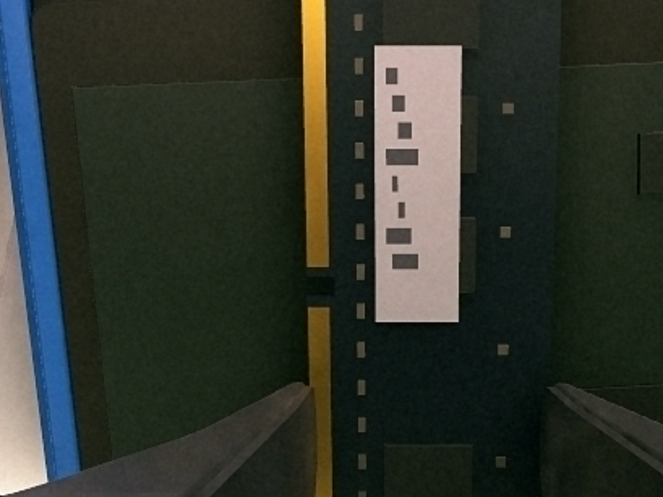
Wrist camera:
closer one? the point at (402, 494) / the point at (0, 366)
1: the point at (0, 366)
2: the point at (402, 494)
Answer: 2: the point at (402, 494)
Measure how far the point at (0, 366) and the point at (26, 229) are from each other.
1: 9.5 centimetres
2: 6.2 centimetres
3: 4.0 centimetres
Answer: 3: 4.0 centimetres
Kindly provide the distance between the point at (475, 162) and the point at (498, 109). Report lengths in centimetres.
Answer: 0.7 centimetres.
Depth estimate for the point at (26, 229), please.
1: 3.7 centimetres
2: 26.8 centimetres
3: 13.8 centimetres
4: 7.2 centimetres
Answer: 3: 13.8 centimetres
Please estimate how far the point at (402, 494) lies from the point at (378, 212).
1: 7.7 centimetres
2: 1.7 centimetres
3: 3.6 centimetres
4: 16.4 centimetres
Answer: 3: 3.6 centimetres
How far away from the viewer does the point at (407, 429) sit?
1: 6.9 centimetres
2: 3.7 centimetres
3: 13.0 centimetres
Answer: 3: 13.0 centimetres
